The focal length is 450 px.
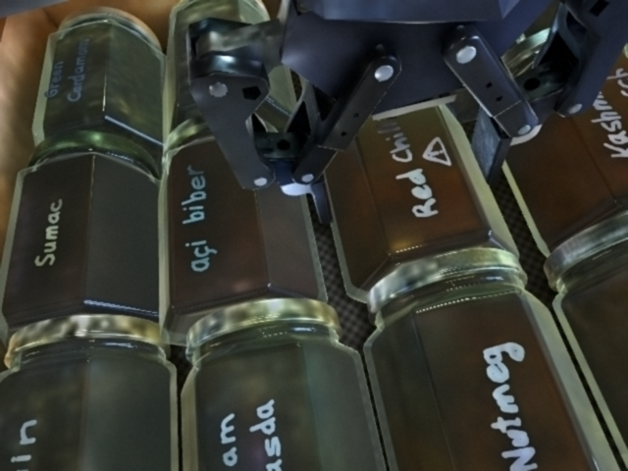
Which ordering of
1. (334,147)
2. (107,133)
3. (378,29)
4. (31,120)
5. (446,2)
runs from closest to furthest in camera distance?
(446,2)
(378,29)
(334,147)
(107,133)
(31,120)

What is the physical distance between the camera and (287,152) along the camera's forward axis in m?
0.179

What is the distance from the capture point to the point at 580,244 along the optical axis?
17.5 cm

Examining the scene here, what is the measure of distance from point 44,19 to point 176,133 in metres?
0.174

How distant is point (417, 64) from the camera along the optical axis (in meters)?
0.144

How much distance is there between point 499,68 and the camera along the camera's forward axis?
14.3cm

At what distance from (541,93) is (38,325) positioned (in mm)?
216

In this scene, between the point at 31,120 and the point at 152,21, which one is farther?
the point at 152,21

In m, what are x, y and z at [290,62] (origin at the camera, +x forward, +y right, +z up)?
(0.137, -0.007, 0.053)

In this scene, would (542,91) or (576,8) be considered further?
(542,91)

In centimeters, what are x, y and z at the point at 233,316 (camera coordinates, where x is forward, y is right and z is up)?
(16.8, -3.0, -3.0)

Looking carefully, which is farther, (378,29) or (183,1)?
(183,1)

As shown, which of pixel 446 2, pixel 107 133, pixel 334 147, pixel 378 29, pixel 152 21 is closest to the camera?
pixel 446 2

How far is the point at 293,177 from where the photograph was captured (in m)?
0.180

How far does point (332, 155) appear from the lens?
0.171 metres

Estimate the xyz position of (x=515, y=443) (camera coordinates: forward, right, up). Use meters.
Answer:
(0.134, 0.060, -0.062)

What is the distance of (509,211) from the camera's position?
24.0 centimetres

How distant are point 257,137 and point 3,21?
20.0 centimetres

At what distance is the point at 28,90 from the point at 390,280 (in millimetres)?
246

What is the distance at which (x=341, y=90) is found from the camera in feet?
0.490

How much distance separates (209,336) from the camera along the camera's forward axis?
0.169 m

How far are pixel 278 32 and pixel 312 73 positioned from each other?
1.6cm

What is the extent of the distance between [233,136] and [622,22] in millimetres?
128
